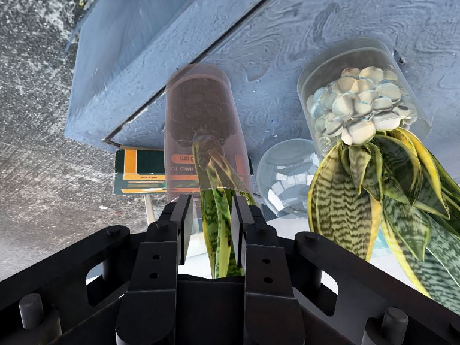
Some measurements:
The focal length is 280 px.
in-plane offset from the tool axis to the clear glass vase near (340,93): right: 15.9 cm, up: 6.4 cm
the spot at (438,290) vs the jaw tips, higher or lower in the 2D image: lower
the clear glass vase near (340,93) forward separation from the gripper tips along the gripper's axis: 23.1 cm
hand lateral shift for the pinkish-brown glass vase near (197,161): left: 1.7 cm
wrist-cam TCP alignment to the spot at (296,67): right: 12.0 cm, up: 10.1 cm
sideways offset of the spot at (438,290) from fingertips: right: 30.5 cm
